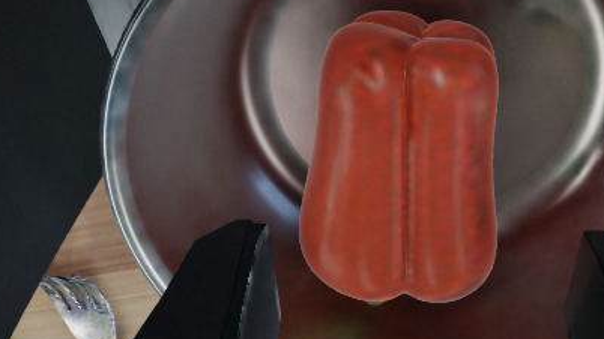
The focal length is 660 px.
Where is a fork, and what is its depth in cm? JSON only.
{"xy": [84, 326], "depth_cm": 23.0}
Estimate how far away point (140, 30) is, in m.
0.093
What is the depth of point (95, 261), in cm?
21.4
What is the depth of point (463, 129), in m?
0.117
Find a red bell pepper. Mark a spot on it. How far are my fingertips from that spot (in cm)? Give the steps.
Where the fingertips would meet: pixel (428, 278), depth ≈ 10.8 cm
Red bell pepper: pixel (401, 176), depth ≈ 12.2 cm
Forward = object depth − fingertip depth = 12.2 − 10.8 = 1.4 cm
Right of the fingertips ≈ -0.4 cm
Down from the fingertips ≈ -1.7 cm
Distance = √(forward² + right² + down²) = √(1.4² + (-0.4)² + (-1.7)²) = 2.2 cm
